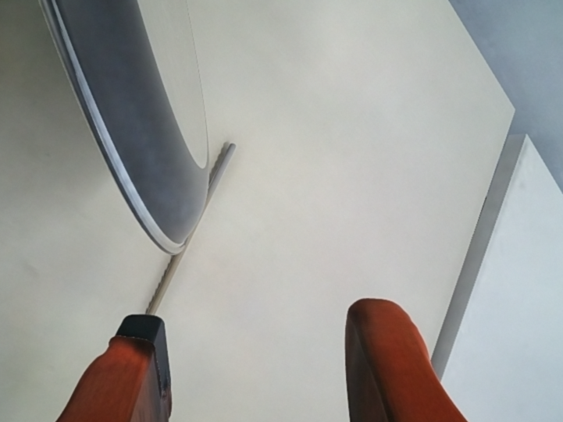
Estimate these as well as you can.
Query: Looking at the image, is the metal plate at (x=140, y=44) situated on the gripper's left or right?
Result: left
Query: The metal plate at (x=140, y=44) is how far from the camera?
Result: about 171 mm
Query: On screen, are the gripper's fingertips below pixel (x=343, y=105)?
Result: yes
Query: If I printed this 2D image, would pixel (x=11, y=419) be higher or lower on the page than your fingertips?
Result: lower
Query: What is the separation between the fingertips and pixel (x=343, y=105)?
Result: about 417 mm
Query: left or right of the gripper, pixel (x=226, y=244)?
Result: left
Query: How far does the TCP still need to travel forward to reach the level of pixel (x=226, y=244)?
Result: about 265 mm
